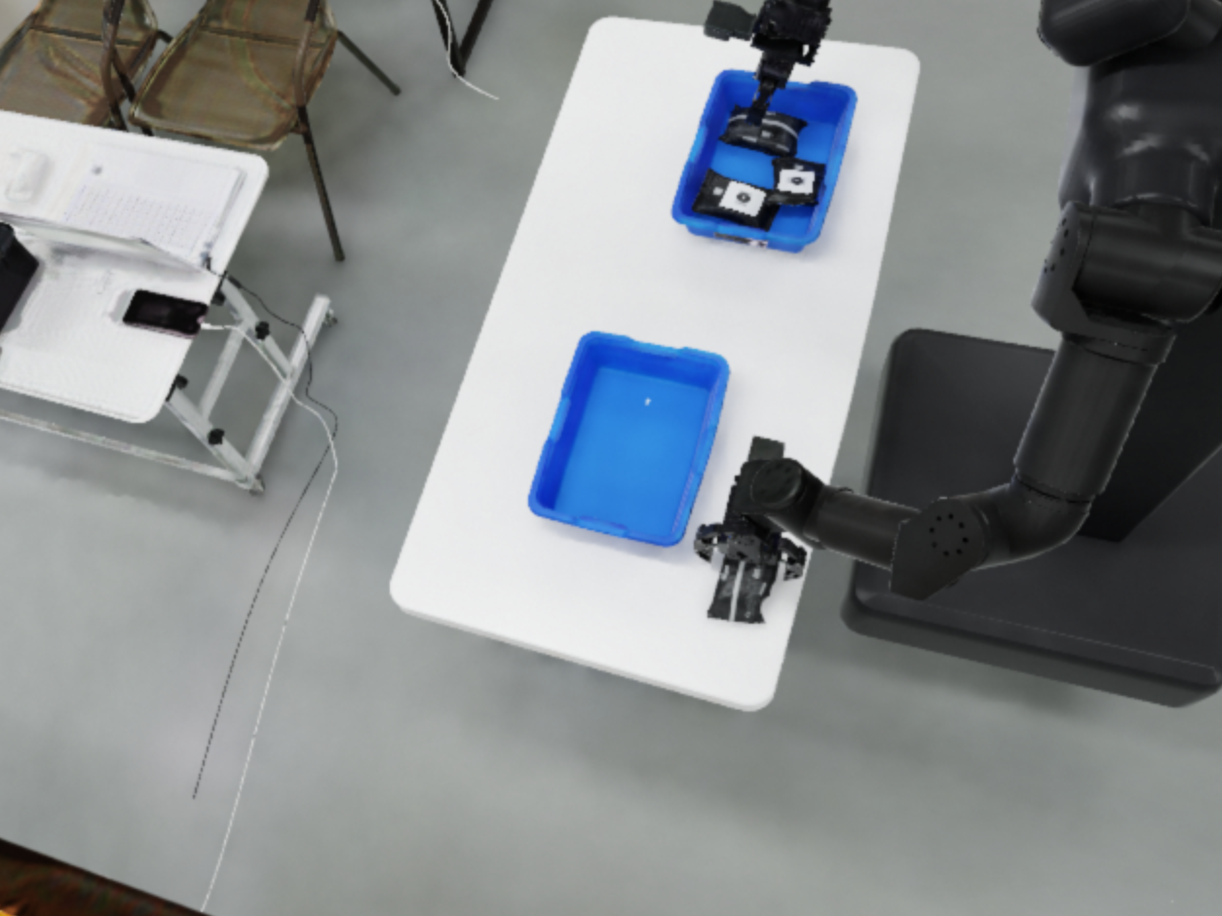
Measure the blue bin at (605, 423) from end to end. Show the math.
Actual size ≈ 24.4 cm
Opposite edges: (554, 415), (709, 457)
Size in pixels = √((709 - 554)² + (457 - 415)²) = 161 px
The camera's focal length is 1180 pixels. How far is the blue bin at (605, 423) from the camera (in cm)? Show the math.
Depth = focal length × actual size / size in pixels = 1180 × 24.4 / 161 = 178.8 cm
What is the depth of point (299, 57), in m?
2.57
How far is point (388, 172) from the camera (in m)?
3.15
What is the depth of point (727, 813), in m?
2.32
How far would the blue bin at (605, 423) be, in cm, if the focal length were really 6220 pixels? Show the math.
Depth = focal length × actual size / size in pixels = 6220 × 24.4 / 161 = 942.7 cm
